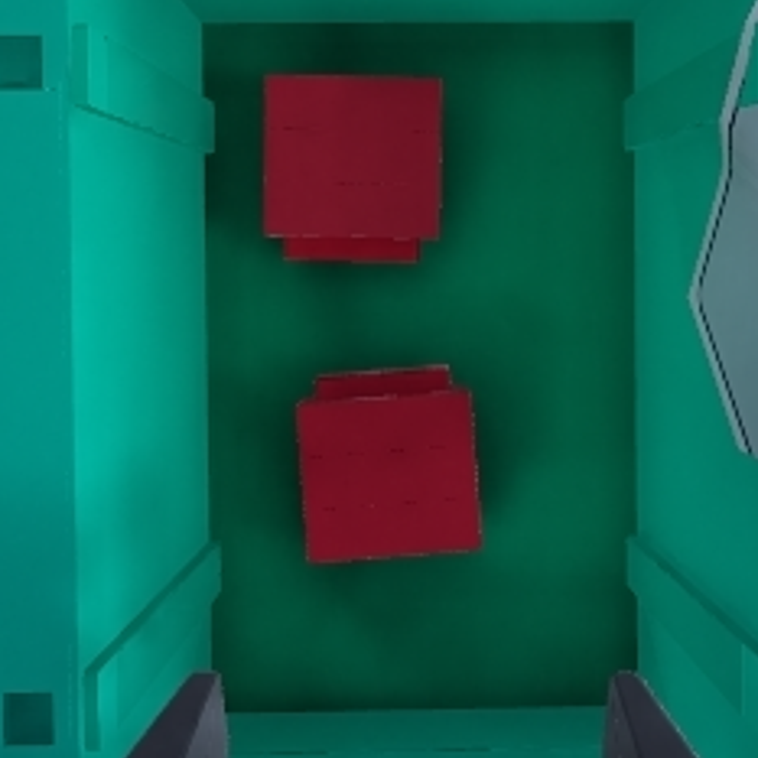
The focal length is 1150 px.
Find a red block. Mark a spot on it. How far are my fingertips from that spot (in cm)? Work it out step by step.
Where the fingertips would meet: at (415, 708), depth ~ 13.3 cm
Red block: at (352, 148), depth ~ 20.6 cm
Ahead = object depth - fingertip depth = 20.6 - 13.3 = 7.3 cm
Right of the fingertips ~ -1.2 cm
Down from the fingertips ~ -7.4 cm
Total distance = sqrt(ahead**2 + right**2 + down**2) = sqrt(7.3**2 + (-1.2)**2 + (-7.4)**2) = 10.5 cm
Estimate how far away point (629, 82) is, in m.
0.224
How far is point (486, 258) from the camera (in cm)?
22.4
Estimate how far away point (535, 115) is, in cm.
22.4
